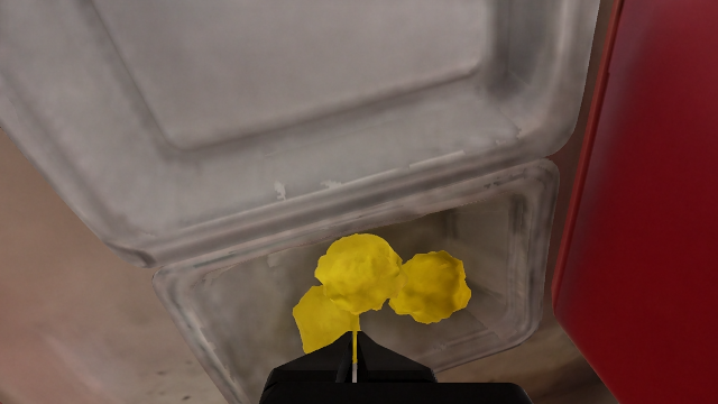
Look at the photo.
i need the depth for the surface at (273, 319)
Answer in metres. approx. 0.188 m
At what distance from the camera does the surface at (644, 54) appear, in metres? approx. 0.135 m
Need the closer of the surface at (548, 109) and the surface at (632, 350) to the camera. the surface at (548, 109)
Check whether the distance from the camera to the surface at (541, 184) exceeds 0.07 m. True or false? true
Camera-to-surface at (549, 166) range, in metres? approx. 0.145 m
